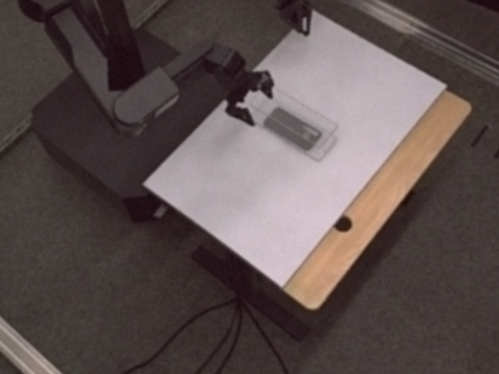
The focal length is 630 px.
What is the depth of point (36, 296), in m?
2.315
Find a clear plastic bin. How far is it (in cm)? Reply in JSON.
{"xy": [304, 131], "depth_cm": 174.5}
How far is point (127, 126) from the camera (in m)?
1.505
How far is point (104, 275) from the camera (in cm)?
233.2
